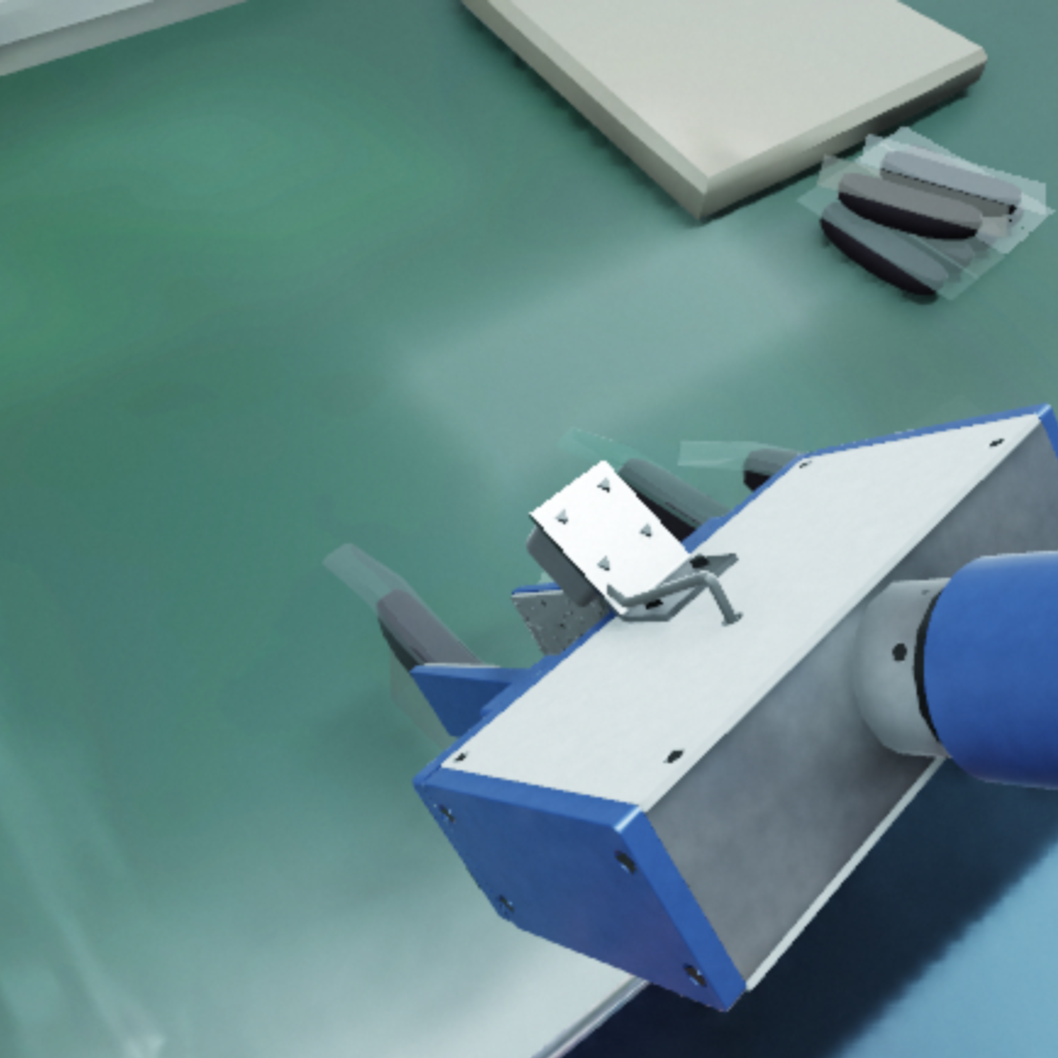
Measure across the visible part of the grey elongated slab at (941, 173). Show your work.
Physical size ≈ 11.2 cm
Opposite edges: (863, 151), (1045, 203)
Size in pixels = sqrt((1045 - 863)^2 + (203 - 151)^2) = 189 px
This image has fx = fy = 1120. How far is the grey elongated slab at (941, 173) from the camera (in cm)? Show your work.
Depth = focal length * physical size / size in pixels = 1120 * 11.2 / 189 = 66.4 cm
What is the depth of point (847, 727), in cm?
22.2
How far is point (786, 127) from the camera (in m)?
0.687
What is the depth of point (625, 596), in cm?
27.4
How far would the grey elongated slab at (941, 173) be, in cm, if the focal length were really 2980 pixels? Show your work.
Depth = focal length * physical size / size in pixels = 2980 * 11.2 / 189 = 176.6 cm
